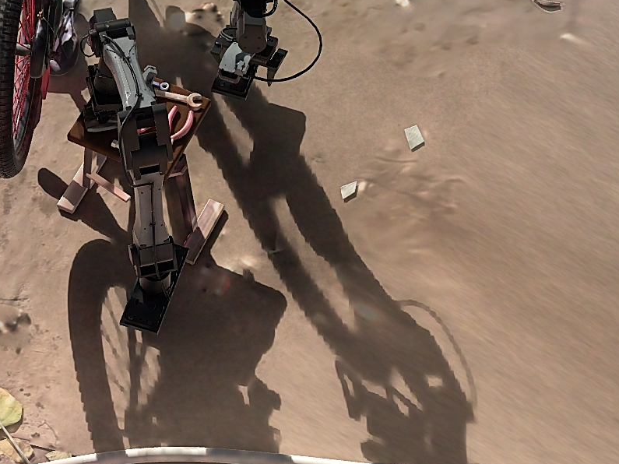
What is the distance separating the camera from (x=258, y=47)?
314.6 centimetres

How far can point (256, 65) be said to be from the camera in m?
3.630

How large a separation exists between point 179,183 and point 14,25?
0.584m

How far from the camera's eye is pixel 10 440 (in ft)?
10.519

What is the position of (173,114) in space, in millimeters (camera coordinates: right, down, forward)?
(-285, -247, 3377)

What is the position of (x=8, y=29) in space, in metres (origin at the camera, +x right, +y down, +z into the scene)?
(-0.550, -0.371, 2.955)

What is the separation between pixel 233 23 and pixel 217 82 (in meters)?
0.159

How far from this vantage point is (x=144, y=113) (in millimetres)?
2995

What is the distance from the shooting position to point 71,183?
3.541 metres

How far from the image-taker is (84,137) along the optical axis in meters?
3.339

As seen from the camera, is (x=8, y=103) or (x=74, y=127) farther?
(x=74, y=127)

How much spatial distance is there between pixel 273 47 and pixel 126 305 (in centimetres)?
60.3

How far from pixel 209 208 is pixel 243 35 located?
1.767 ft

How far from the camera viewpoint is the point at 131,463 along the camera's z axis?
3.186 metres

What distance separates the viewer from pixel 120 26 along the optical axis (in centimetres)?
310.1

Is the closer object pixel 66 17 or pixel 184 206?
pixel 184 206

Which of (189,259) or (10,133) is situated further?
(189,259)
